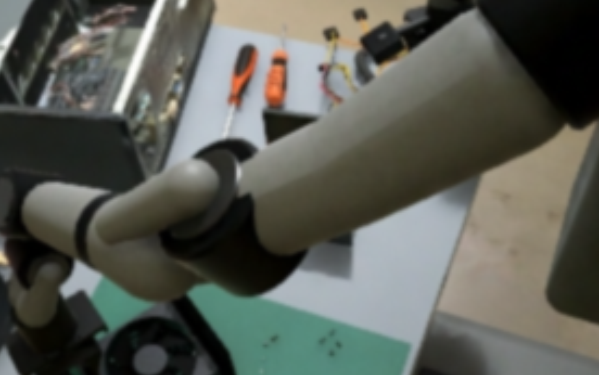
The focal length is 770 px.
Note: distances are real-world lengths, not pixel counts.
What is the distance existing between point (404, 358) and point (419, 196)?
51.8 centimetres

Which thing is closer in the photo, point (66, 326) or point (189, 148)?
point (66, 326)

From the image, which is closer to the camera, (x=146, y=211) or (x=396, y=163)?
(x=396, y=163)

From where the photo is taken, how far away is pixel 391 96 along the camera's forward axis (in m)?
0.411

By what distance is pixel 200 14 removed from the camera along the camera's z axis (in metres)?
1.220

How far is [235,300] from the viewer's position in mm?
962

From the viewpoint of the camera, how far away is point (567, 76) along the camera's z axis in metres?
0.375

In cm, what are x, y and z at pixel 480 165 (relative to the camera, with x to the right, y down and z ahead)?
(9.0, -1.1, 41.3)

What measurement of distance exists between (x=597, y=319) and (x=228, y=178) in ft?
1.497

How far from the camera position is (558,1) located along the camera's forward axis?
1.216ft

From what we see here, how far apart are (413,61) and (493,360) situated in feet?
3.659

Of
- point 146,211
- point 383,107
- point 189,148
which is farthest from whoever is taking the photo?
point 189,148

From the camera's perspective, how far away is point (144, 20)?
1284 mm

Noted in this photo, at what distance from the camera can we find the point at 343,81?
3.873 ft

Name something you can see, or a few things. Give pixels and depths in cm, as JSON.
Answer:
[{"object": "open grey computer case", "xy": [40, 5], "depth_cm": 113.2}]

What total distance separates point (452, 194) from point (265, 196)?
636 millimetres

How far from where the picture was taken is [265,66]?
1.212 meters

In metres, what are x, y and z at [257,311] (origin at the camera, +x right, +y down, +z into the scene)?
(-0.054, 0.153, 0.951)
